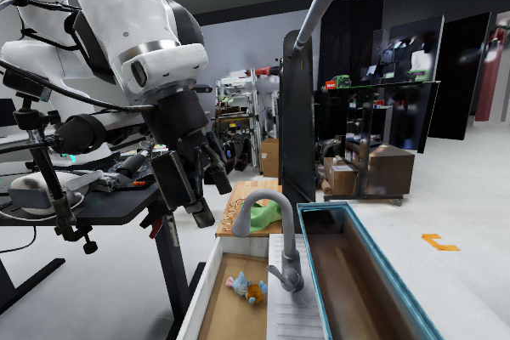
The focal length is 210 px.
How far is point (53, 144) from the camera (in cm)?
20.2
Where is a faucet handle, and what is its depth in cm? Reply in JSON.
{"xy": [291, 280], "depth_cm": 38.7}
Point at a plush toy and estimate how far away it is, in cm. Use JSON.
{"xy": [256, 291], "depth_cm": 50.7}
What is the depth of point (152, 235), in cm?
66.9
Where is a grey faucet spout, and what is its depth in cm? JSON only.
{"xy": [239, 229], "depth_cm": 41.1}
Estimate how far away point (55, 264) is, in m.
1.33
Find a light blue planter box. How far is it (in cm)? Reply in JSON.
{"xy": [383, 306], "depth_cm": 27.1}
